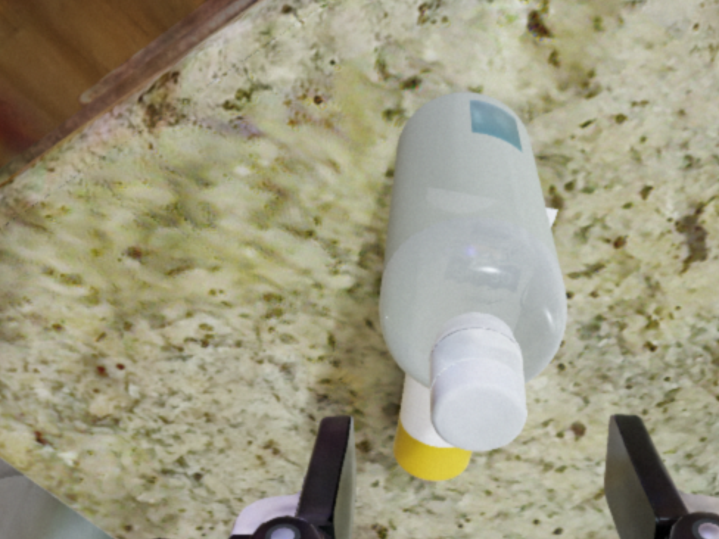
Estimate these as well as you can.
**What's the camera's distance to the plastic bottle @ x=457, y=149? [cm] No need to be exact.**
26 cm

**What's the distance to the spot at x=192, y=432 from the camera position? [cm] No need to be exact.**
44 cm

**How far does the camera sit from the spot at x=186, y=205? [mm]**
350 mm

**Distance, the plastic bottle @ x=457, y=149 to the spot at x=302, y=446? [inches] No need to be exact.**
10 in

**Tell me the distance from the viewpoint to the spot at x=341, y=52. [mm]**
301 mm

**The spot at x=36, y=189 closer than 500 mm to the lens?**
yes

